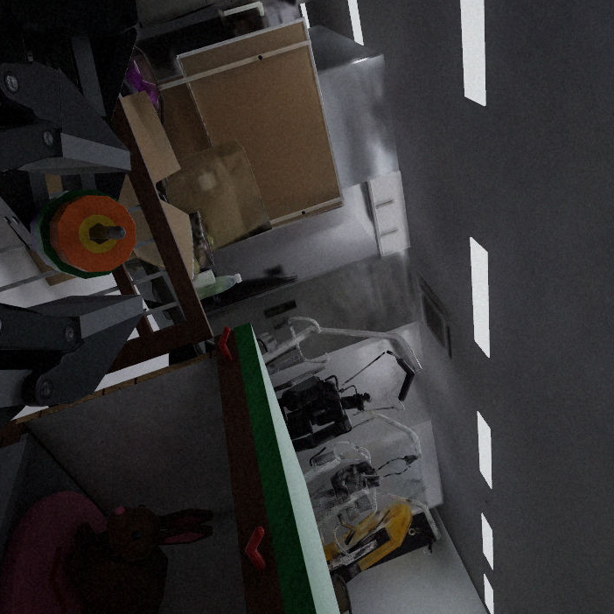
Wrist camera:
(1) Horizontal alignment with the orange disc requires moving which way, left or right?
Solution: Left!
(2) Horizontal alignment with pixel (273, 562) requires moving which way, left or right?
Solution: Right!
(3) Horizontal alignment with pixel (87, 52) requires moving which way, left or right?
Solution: Left!
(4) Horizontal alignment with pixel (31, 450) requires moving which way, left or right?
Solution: Left!
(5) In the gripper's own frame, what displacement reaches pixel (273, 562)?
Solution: You'd move 2.1 inches right, 5.3 inches down and 1.0 inches forward.
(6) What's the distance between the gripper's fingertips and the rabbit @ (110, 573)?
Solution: That's about 9.1 inches.
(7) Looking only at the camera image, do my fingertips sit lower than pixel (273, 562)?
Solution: No.
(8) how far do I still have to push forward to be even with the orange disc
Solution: About 0.9 inches, forward only.
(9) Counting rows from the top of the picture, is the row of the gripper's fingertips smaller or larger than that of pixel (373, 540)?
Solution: The row number is smaller for the gripper's fingertips.
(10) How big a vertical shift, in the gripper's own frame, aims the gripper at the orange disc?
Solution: Just 0.3 inches up.
